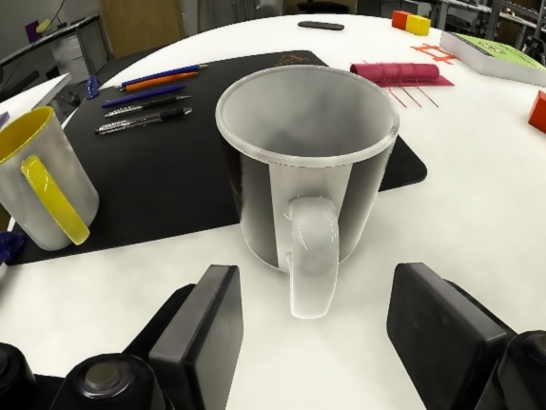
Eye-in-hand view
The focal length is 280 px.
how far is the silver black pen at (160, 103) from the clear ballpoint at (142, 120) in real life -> 4.5 centimetres
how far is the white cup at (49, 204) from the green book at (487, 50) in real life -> 72.4 centimetres
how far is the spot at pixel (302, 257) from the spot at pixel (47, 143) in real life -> 19.2 centimetres
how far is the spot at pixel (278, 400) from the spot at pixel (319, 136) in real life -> 16.8 centimetres
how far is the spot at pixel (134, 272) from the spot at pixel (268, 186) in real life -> 13.4 centimetres
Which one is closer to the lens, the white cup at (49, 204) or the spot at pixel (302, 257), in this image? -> the spot at pixel (302, 257)
